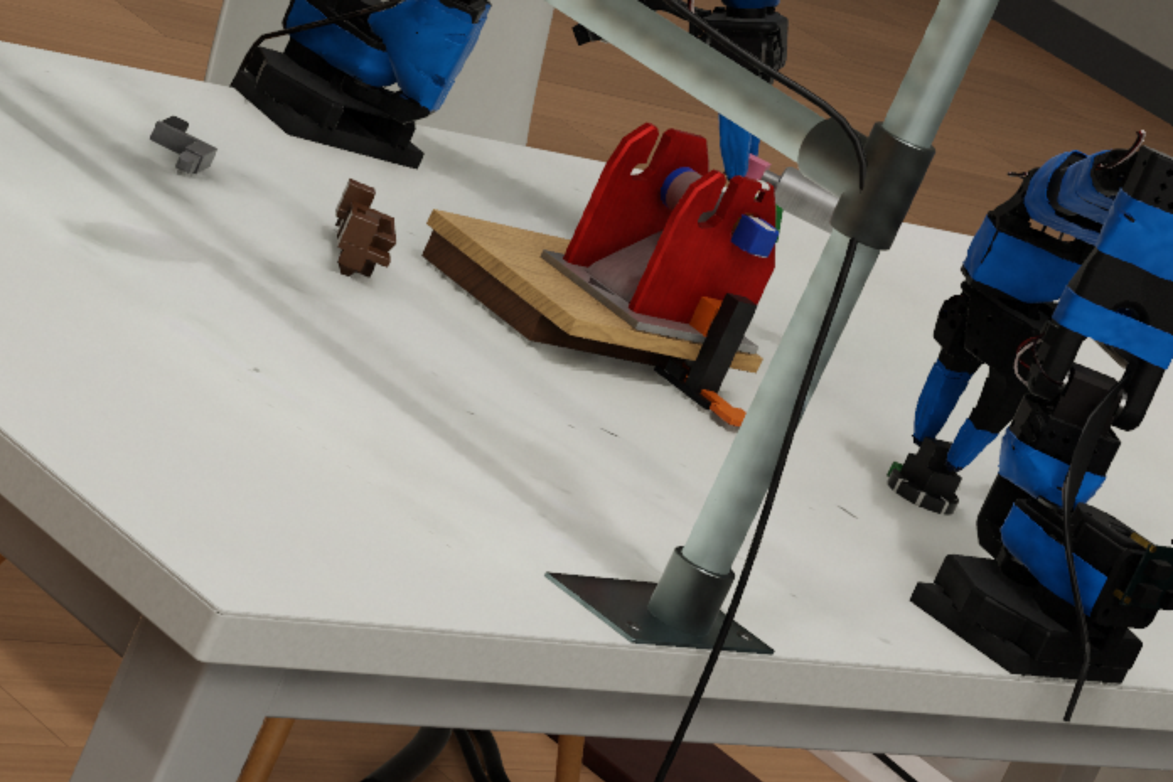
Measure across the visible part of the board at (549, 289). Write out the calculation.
True size ≈ 14.2 cm
Endpoints: (450, 212), (644, 364)
Size in pixels = √((644 − 450)² + (364 − 212)²) = 246 px
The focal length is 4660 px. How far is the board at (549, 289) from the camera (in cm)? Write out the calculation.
Distance = focal length × true size / size in pixels = 4660 × 14.2 / 246 = 269.0 cm
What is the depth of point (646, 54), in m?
2.245
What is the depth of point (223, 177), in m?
2.654
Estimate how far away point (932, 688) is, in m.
2.340
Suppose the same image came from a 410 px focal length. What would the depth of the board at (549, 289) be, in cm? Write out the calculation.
Distance = focal length × true size / size in pixels = 410 × 14.2 / 246 = 23.7 cm
